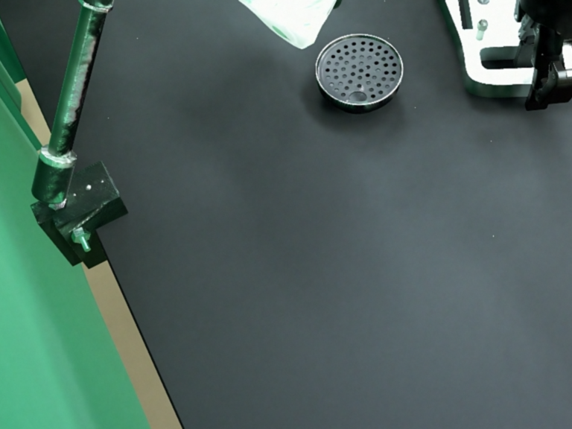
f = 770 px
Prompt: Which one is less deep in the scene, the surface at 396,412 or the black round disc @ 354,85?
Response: the surface at 396,412

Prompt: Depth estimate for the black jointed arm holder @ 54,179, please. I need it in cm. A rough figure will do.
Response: approx. 68 cm

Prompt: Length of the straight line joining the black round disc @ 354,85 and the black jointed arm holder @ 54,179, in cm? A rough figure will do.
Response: approx. 31 cm

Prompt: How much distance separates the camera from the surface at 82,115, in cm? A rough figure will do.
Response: approx. 82 cm

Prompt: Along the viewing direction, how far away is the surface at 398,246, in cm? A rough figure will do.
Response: approx. 73 cm

